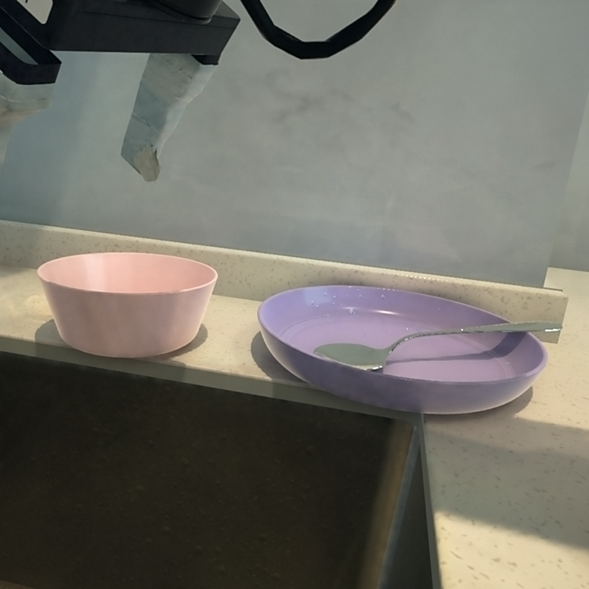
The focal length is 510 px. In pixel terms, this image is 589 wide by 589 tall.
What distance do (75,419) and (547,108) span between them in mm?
439

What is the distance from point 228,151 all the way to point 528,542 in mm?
390

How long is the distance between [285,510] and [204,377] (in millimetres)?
105

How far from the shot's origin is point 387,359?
0.362 meters

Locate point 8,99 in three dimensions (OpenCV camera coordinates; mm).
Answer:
(-84, -57, 150)

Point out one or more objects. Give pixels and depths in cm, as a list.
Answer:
- pink bowl (172, 293): 31.1 cm

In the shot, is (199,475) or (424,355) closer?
(199,475)

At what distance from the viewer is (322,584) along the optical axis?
0.347m

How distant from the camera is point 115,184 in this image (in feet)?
1.649

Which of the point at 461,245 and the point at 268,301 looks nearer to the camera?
the point at 268,301

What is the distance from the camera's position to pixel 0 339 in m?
0.354

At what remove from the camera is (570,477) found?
0.248m

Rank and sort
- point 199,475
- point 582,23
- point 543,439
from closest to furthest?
point 543,439
point 199,475
point 582,23

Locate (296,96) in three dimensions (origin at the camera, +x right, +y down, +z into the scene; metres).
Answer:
(0.002, -0.175, 0.453)

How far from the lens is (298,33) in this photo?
0.439m

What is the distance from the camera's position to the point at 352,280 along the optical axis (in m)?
0.466

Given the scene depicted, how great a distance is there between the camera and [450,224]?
456mm

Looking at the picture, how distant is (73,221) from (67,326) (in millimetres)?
238
